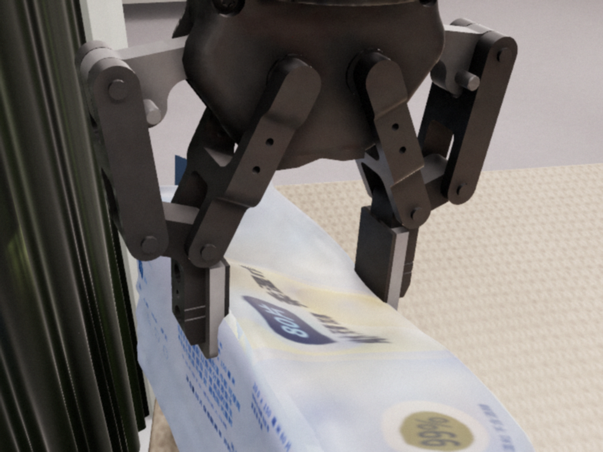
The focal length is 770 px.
larger camera distance the point at [211, 241] or the point at [275, 199]	the point at [275, 199]
range to the point at [352, 278]	289 millimetres
the point at [409, 40] z-depth	229 millimetres
farther one between the point at [183, 449] and the point at [450, 65]	the point at [183, 449]
